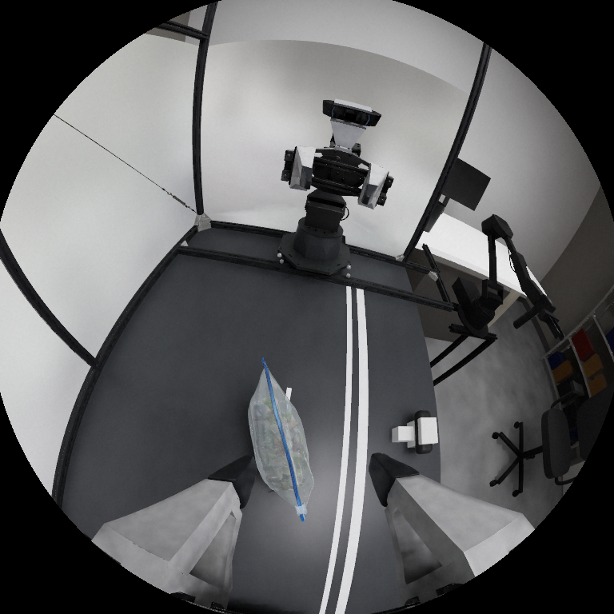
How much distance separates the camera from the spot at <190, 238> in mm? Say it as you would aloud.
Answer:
Six hundred twenty-four millimetres.
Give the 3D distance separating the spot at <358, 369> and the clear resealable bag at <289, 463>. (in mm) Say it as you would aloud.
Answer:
Two hundred eighty-one millimetres.
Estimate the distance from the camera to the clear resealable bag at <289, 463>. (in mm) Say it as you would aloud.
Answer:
One hundred eighty-seven millimetres.
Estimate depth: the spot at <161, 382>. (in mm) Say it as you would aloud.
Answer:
Three hundred forty-one millimetres.
